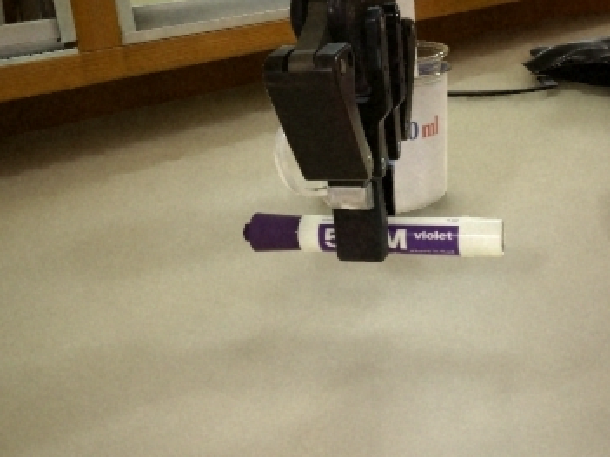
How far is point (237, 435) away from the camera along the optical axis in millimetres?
293

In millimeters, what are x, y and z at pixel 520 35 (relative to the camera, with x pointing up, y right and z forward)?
(329, 367, 1329)

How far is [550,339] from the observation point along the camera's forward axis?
0.337m

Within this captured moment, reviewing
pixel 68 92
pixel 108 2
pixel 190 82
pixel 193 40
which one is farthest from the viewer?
pixel 190 82

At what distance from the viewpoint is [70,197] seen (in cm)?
61.8

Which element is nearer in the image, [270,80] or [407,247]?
[270,80]

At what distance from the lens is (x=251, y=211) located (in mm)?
545

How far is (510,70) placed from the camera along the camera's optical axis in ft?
3.295

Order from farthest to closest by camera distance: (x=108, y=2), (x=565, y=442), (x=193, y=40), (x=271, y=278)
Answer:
(x=193, y=40) → (x=108, y=2) → (x=271, y=278) → (x=565, y=442)

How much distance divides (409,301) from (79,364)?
0.515 feet

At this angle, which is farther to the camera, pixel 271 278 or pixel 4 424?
pixel 271 278

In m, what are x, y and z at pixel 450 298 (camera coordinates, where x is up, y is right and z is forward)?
(-0.034, 0.072, 0.386)

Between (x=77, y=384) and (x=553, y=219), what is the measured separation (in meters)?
0.293

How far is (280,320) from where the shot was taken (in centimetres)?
38.0

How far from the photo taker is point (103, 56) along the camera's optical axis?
0.657 m

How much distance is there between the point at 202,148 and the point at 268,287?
34.1cm

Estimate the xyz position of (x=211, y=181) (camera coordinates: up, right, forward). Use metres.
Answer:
(0.037, -0.074, 0.625)

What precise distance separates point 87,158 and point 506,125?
1.265ft

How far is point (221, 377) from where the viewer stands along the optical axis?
334mm

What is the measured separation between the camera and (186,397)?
0.322 metres

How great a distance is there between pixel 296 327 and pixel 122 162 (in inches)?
15.26

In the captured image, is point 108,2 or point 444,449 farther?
point 108,2

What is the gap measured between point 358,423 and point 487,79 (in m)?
0.741
